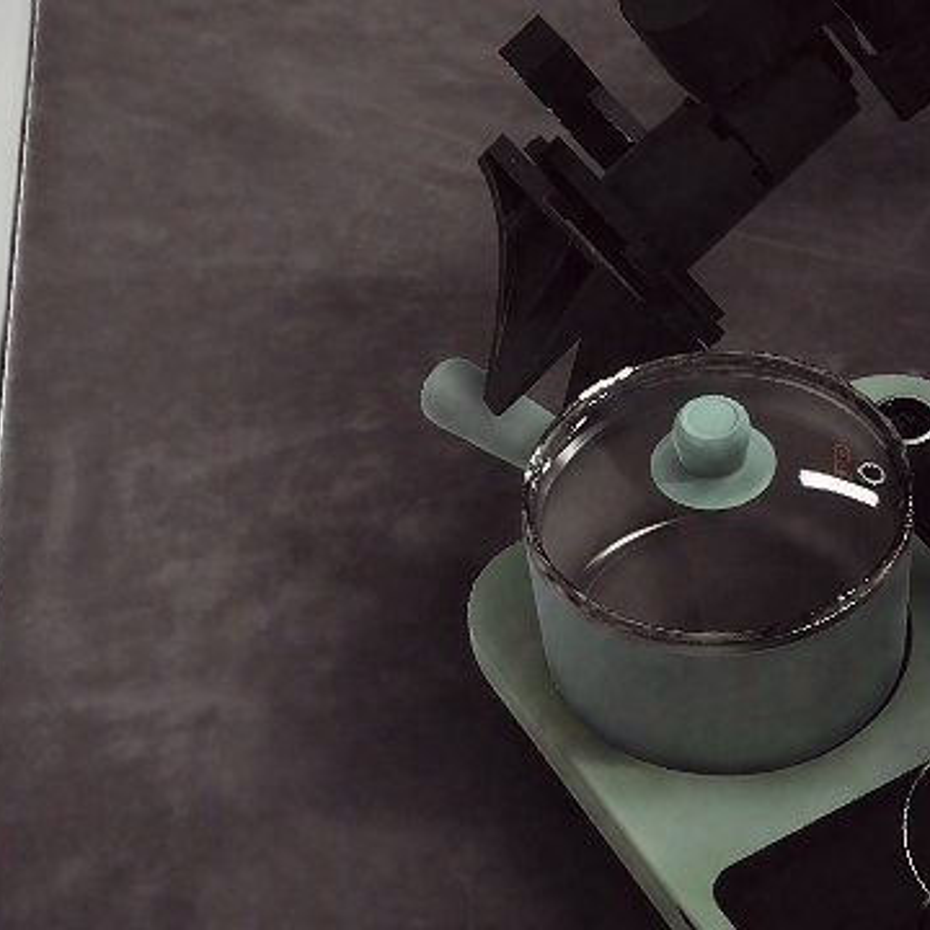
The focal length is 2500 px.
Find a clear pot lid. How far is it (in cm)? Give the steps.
Location: (802, 458)
Endpoints: (521, 496), (913, 496)
Size in the image = 913 − 521 = 392 px
Real size ≈ 15.6 cm
Depth = focal length × real size ÷ size in the image = 2500 × 15.6 ÷ 392 = 99.5 cm
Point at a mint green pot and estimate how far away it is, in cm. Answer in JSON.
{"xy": [644, 706], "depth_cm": 100.7}
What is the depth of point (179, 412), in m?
1.306
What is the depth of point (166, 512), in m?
1.258
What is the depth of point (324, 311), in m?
1.340
